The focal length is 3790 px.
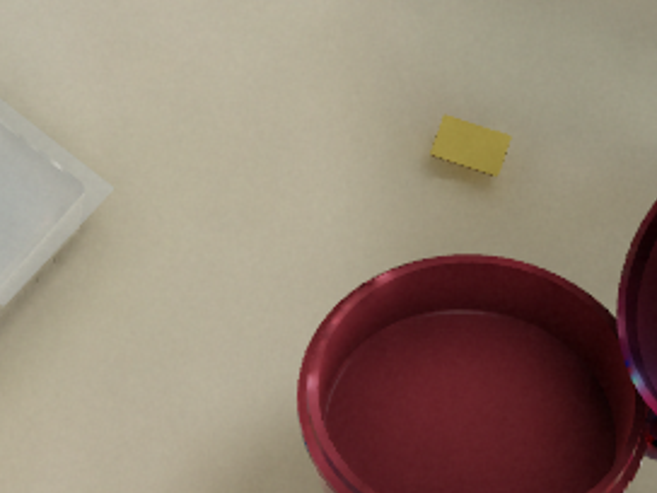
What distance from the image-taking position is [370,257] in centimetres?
50.1

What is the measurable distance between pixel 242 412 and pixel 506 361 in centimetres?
7.6

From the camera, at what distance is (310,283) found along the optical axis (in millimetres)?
499

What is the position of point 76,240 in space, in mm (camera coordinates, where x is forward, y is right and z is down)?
(498, -33, -1)

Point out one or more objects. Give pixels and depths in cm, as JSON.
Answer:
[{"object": "dark red round container", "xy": [455, 375], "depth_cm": 42.0}]

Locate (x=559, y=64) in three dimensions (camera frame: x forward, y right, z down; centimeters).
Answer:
(51.4, 3.1, -2.5)

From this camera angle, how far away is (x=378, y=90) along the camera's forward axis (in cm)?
51.0

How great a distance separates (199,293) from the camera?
49.7 cm

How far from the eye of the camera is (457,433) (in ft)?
1.366

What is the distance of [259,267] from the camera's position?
0.499 m

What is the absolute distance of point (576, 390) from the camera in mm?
420

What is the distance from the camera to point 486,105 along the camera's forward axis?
51.1 centimetres
